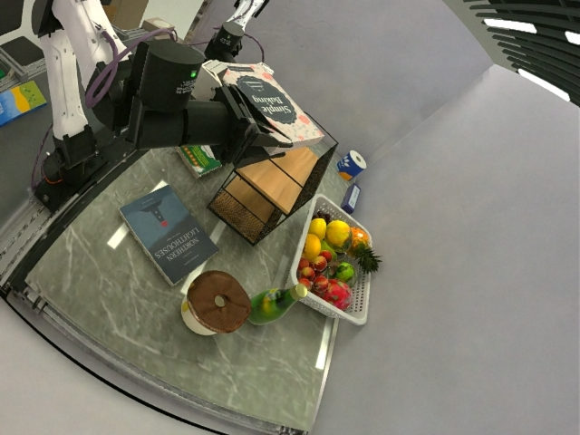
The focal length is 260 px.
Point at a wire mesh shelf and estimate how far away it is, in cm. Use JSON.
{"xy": [261, 211], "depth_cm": 74.5}
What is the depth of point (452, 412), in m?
0.285
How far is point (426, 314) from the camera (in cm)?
48.1
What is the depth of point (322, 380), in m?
0.582
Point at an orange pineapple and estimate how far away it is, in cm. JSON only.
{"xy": [370, 263], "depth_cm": 70.2}
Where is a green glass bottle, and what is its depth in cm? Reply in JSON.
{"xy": [262, 312], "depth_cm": 50.7}
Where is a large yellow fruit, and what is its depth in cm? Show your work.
Pixel: (337, 231)
Edges: (338, 220), (338, 251)
Size in pixels = 251 - 220 = 31 px
True size ≈ 8.9 cm
Distance = focal length * true size / size in pixels = 260 * 8.9 / 31 = 74.6 cm
